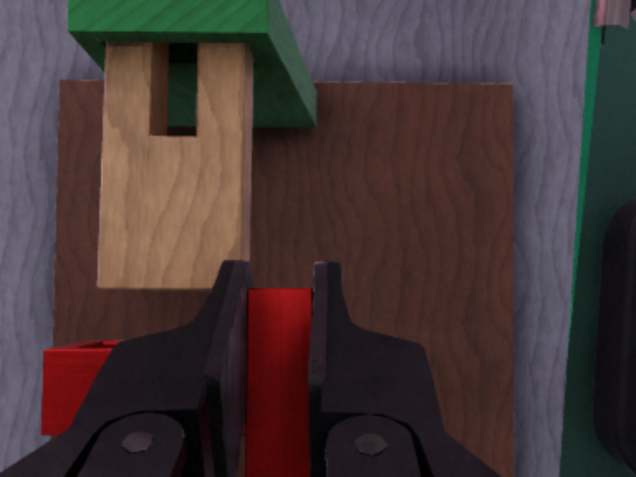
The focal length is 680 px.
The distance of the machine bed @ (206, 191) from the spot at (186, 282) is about 0.022 m.
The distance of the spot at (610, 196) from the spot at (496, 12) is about 0.928 m.
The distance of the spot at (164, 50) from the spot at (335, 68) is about 0.111 m.
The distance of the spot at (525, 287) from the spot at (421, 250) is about 0.047 m.
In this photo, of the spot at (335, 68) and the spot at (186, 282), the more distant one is the spot at (335, 68).
